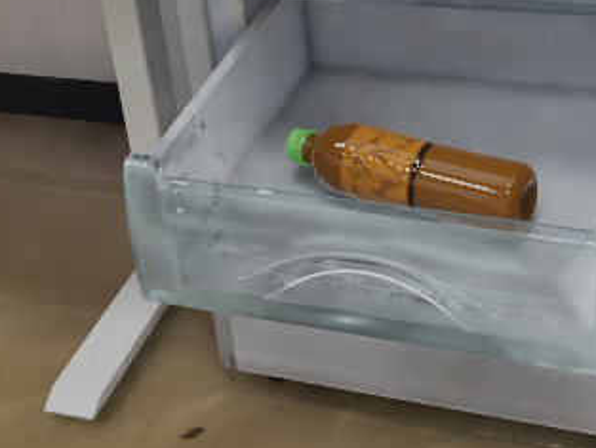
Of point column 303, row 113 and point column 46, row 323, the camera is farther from point column 46, row 323.
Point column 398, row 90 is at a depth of 1.22 meters.
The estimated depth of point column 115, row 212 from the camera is 1.69 meters.
